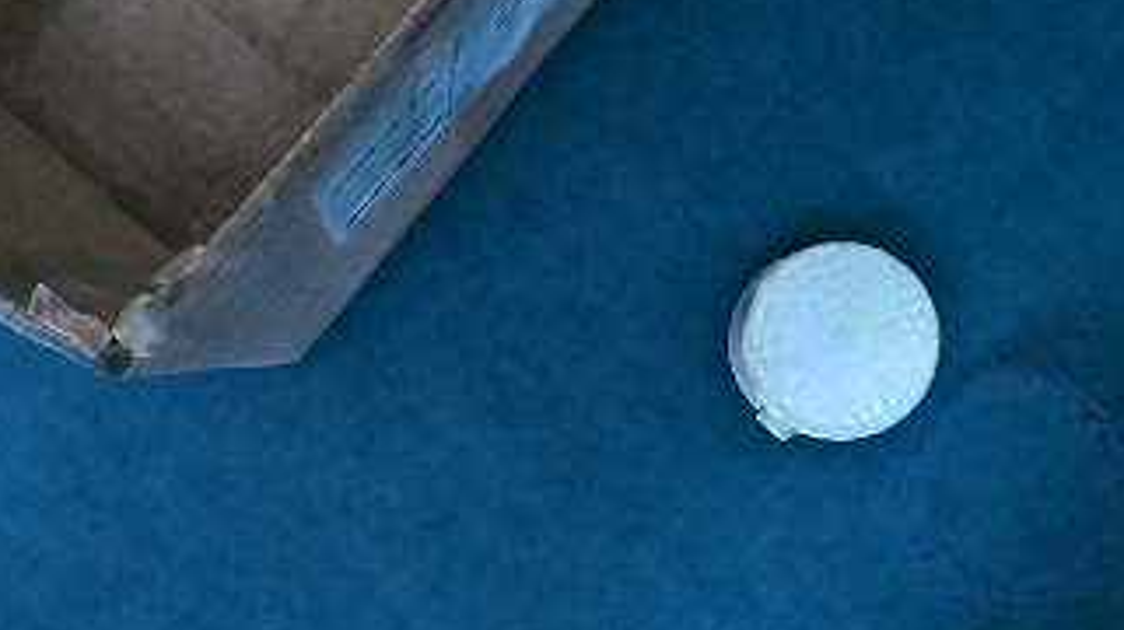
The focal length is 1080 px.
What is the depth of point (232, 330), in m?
0.222
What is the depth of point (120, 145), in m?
0.320
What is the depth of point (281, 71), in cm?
32.2
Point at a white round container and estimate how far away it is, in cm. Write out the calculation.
Location: (824, 365)
Edge pixels: (742, 389), (927, 296)
Apparent size = √((927 − 742)² + (389 − 296)²) = 207 px
Actual size ≈ 5.7 cm
Distance from the camera = focal length × actual size / apparent size = 1080 × 5.7 / 207 = 29.7 cm
